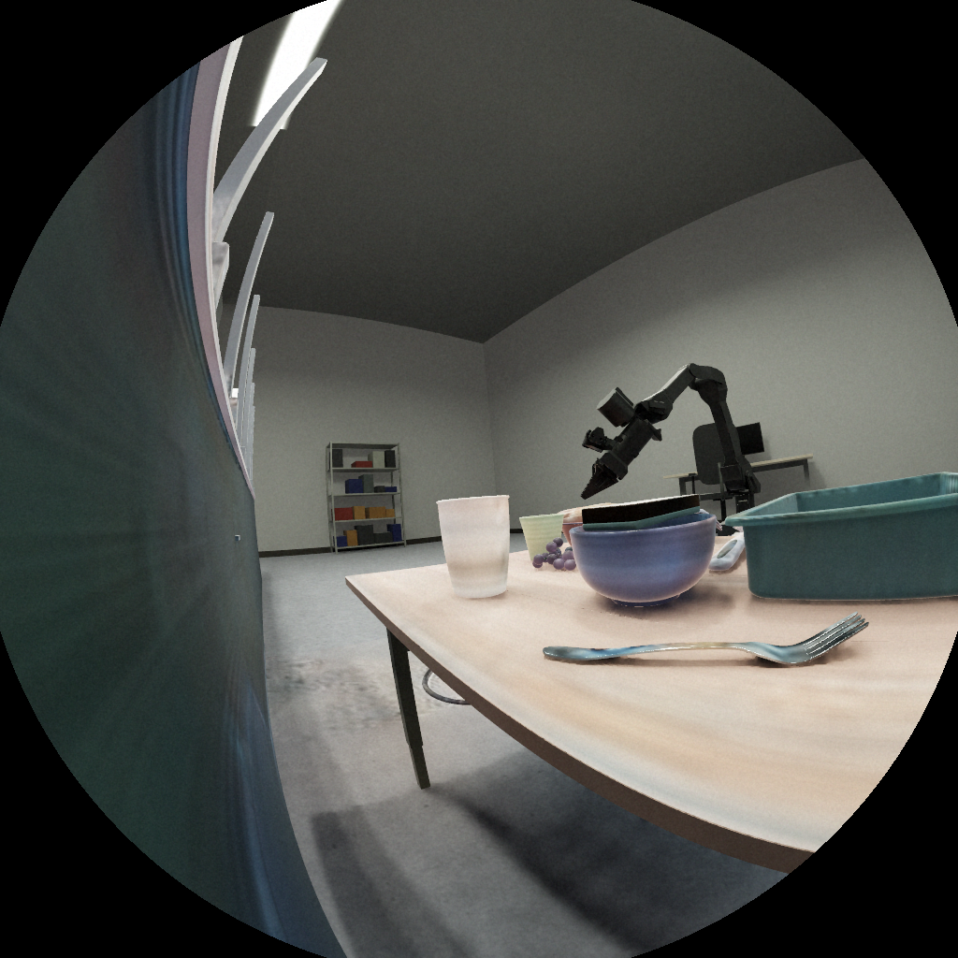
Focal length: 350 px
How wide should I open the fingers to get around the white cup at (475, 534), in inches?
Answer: 2.9 in
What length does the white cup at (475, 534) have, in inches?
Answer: 4.3 in
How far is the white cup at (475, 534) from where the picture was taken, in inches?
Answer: 14.2 in
